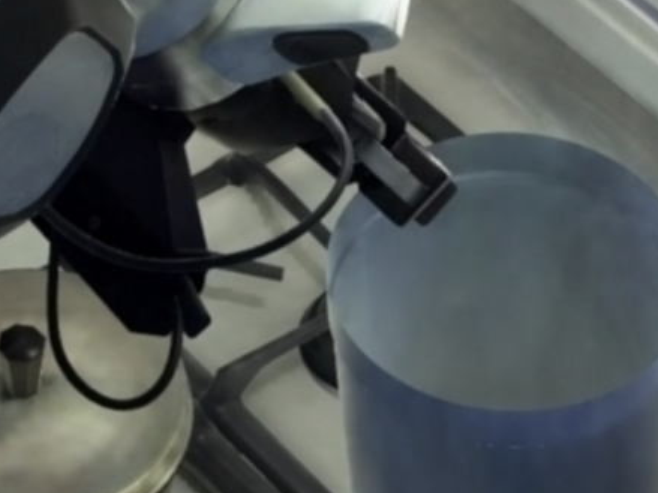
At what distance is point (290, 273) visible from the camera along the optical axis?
2.00m

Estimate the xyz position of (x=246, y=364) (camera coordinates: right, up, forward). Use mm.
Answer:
(-41, -58, 1905)

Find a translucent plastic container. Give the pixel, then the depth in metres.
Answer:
[483,313], 1.599 metres

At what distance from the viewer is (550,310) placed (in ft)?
5.22

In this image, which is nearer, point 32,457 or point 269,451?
point 32,457

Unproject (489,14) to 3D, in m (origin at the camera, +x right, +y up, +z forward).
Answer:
(0.085, 0.124, 2.057)

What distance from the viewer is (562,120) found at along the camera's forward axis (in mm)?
2040

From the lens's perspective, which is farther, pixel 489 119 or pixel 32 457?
pixel 489 119

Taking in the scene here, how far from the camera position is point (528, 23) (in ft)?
6.67

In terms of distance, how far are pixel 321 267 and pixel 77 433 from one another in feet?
0.88

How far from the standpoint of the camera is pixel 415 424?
1.46 metres

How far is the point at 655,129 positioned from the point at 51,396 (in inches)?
14.96

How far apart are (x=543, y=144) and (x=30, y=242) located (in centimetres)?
51.5

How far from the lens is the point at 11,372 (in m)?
1.76

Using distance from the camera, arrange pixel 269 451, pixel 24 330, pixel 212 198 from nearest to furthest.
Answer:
1. pixel 24 330
2. pixel 269 451
3. pixel 212 198

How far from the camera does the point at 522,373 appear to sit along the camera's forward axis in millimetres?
1626

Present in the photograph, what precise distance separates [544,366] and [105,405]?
0.32m

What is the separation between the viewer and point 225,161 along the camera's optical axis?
6.638 feet
